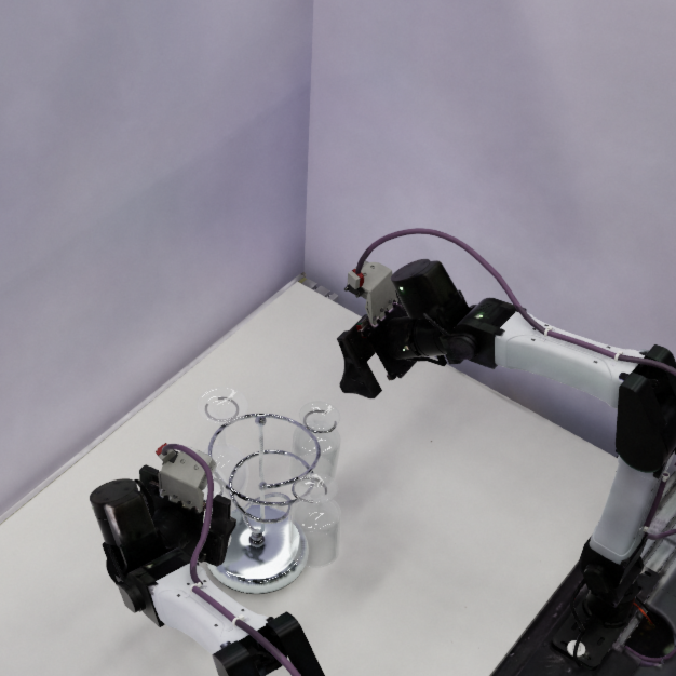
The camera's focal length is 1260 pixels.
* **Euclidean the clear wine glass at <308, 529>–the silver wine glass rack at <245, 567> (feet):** 0.8
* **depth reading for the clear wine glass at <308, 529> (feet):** 5.2
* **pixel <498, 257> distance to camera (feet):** 6.5
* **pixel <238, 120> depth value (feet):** 6.2
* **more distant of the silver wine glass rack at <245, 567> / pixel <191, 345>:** pixel <191, 345>
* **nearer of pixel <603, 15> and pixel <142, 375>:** pixel <603, 15>
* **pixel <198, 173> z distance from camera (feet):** 6.1
